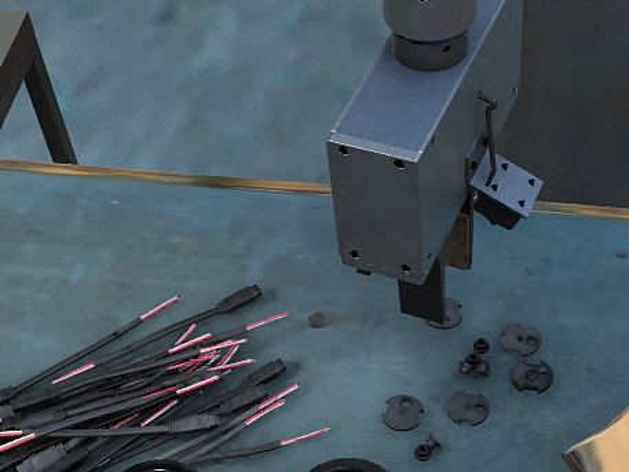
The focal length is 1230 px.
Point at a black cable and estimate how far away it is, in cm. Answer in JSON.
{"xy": [152, 402], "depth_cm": 70.1}
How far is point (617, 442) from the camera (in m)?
0.514
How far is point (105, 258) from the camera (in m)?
0.792
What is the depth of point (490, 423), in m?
0.693
